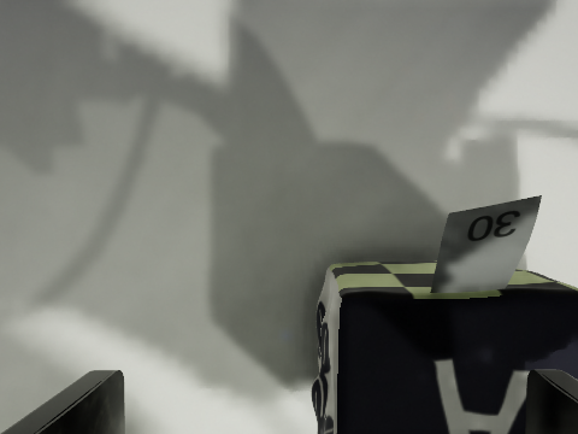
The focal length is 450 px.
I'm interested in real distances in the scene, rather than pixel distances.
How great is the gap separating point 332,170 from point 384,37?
0.205 ft

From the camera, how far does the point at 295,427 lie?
20.2 cm

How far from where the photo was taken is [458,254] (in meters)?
0.106

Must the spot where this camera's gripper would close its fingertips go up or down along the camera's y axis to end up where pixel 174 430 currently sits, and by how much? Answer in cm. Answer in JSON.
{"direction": "down", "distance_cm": 5.2}

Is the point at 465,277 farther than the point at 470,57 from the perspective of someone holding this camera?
No

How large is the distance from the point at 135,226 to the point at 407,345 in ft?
0.442

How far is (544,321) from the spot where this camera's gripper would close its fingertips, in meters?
0.061

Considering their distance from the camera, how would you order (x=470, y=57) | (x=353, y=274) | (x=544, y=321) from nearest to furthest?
(x=544, y=321) < (x=353, y=274) < (x=470, y=57)

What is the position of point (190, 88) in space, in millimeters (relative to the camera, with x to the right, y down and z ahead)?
(-43, -56, 202)

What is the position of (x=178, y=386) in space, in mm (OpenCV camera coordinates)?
(-49, 75, 205)

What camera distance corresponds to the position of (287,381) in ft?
0.662

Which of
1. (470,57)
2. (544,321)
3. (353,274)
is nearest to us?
(544,321)

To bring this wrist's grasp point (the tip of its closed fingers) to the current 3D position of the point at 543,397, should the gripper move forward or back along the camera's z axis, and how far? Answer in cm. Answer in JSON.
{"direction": "back", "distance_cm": 2.5}

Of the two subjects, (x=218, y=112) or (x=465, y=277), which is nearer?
(x=465, y=277)

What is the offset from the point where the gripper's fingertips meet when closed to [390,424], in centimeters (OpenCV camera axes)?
(1.9, 1.3, 1.0)

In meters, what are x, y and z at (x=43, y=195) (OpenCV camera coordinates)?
(-0.107, -0.009, 0.207)

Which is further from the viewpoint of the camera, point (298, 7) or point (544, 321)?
point (298, 7)

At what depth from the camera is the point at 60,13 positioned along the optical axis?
0.671 feet

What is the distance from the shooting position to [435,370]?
11.7cm

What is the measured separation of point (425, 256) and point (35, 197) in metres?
0.174

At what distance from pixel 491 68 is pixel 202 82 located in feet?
0.418

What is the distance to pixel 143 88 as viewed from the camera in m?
0.203

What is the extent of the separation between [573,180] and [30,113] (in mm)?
241

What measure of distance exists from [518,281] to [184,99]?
152 millimetres

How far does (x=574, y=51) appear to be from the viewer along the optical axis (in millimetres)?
192

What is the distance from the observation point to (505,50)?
0.193 m

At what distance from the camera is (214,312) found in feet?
0.667
